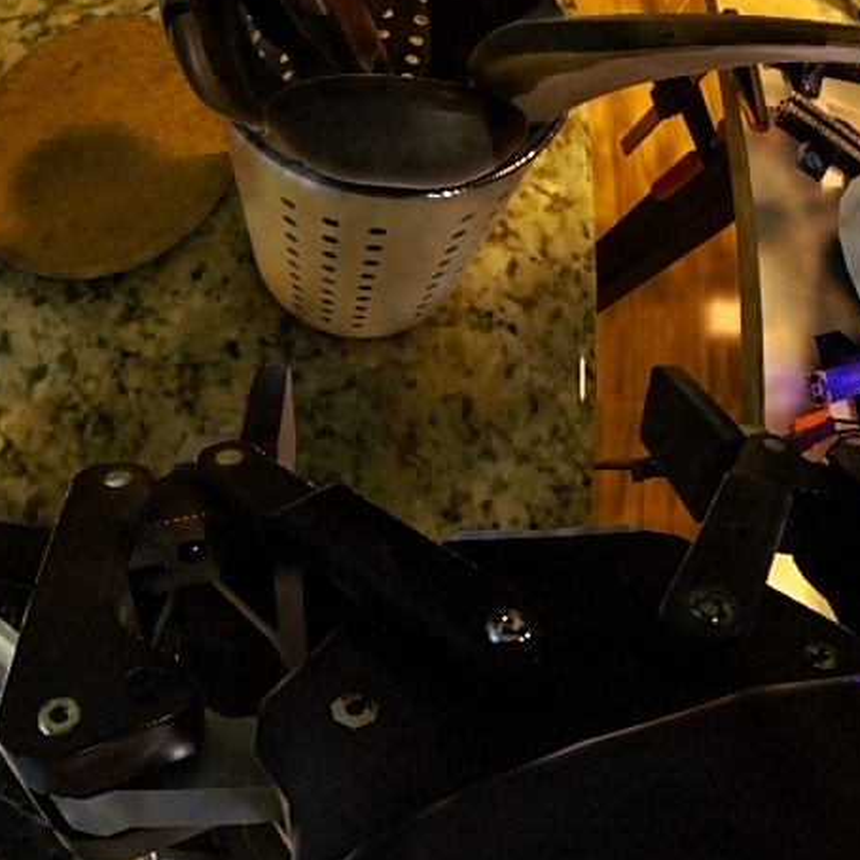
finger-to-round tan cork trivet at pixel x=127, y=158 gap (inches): 11.0
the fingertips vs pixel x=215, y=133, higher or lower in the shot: lower
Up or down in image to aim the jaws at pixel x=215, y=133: up
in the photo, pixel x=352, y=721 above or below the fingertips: below
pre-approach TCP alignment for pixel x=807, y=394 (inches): right by 11.8 / down by 4.7
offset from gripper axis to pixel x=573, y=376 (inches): right by 3.7 / down by 3.3
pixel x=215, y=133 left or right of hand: left
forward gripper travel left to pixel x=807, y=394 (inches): 8.6
